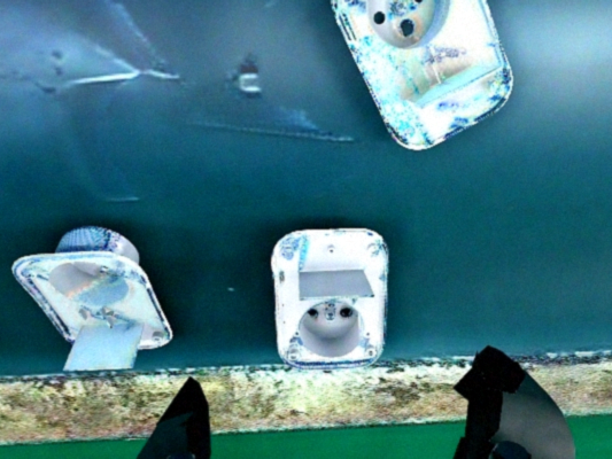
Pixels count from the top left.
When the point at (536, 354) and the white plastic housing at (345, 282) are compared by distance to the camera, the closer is the white plastic housing at (345, 282).
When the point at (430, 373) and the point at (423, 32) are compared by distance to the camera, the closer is the point at (423, 32).
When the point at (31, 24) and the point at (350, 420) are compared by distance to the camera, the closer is the point at (31, 24).
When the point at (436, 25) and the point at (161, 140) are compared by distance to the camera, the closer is the point at (436, 25).
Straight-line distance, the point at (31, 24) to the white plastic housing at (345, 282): 17.5 cm.
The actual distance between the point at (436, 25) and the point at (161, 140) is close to 13.4 cm.
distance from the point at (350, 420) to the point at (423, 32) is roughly 22.3 cm
